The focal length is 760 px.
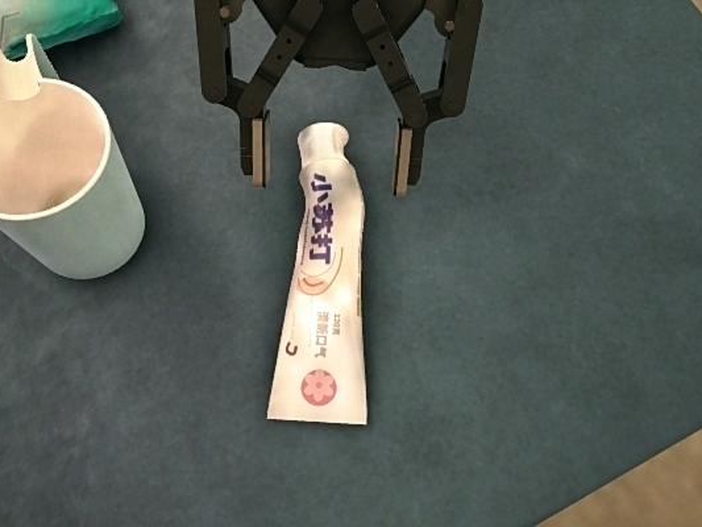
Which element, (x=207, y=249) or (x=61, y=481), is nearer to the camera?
(x=61, y=481)

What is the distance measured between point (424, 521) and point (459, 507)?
20 millimetres

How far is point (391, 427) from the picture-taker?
42.6 centimetres

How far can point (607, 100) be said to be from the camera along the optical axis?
0.507 metres

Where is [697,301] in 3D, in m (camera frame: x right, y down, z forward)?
(0.208, 0.023, 0.457)

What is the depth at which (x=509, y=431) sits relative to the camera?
42.6cm

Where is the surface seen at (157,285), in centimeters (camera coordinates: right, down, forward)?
(-11.6, 1.3, 45.4)

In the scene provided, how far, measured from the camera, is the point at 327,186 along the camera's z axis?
44.5 cm

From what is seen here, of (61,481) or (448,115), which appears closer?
(448,115)

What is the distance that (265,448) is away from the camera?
420 mm

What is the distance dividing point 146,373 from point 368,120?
21.2cm

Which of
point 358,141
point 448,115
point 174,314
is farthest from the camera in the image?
point 358,141

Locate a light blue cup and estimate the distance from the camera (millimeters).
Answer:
[20, 154], 423 millimeters

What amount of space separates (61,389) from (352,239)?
7.33 inches

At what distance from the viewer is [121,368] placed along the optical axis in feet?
1.427

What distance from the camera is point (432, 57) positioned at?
0.517 meters

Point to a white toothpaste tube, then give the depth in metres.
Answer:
(333, 391), 0.425 metres

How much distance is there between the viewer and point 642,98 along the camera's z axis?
509mm

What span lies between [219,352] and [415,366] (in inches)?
4.49
